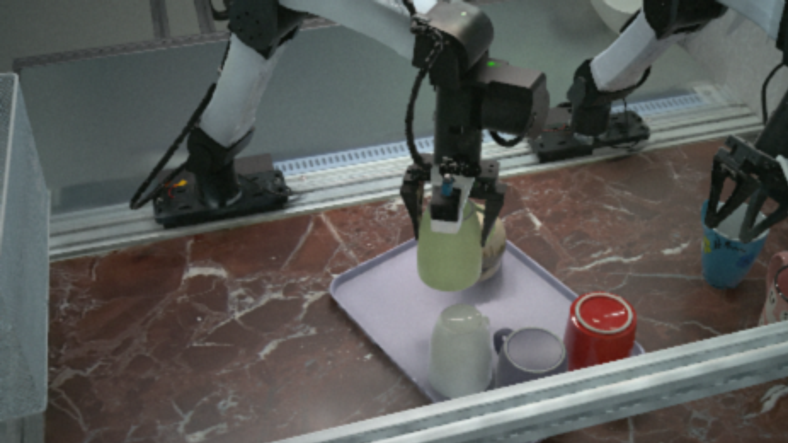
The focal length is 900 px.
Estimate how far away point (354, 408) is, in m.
1.10
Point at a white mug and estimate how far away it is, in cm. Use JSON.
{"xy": [463, 336], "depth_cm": 105.3}
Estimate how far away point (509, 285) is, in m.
1.26
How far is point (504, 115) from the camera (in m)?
0.99
